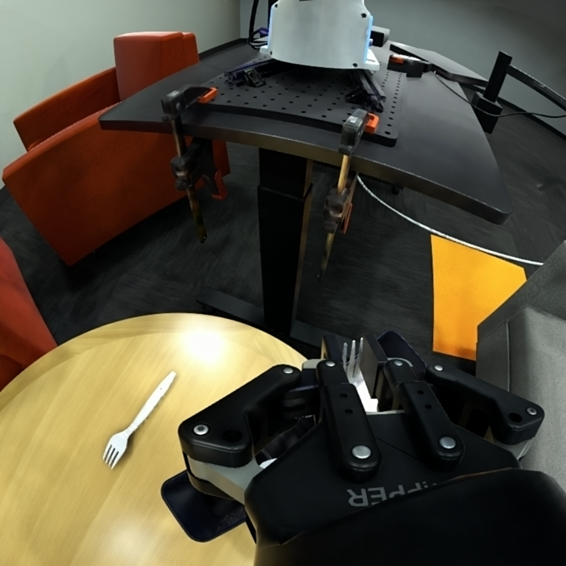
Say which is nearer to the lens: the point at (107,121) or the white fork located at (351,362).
The white fork located at (351,362)

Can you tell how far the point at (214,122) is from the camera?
About 31cm

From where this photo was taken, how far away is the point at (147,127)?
About 33cm

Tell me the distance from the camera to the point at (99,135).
About 66cm

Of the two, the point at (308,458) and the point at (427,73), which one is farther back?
The point at (427,73)

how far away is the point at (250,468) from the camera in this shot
About 7cm

